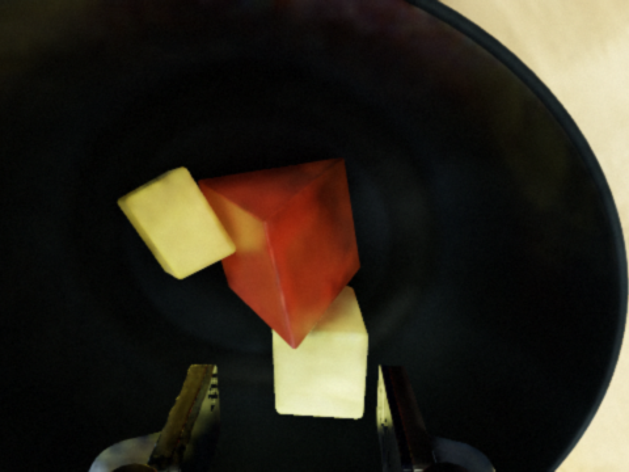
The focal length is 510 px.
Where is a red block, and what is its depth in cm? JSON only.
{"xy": [286, 213], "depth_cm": 12.8}
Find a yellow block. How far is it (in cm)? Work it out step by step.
Pixel: (198, 239)
Endpoints: (149, 181), (203, 267)
Apparent span = √((203 − 149)² + (267 − 181)²) = 102 px
Physical span ≈ 2.8 cm
Depth = focal length × physical span ÷ apparent span = 510 × 2.8 ÷ 102 = 14.0 cm
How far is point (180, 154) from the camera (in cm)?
15.3
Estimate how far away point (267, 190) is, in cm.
13.8
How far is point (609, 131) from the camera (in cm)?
15.9
